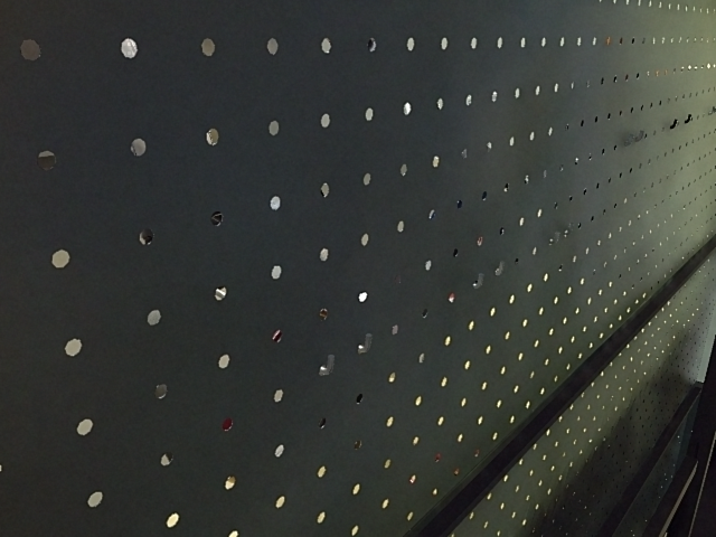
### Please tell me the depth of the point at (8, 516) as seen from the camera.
Close to 6.7 in.

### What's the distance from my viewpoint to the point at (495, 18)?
11.9 in from the camera.

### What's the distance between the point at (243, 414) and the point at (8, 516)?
About 3.2 in, straight-line.

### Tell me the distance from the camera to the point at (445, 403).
I'd estimate 14.3 in.

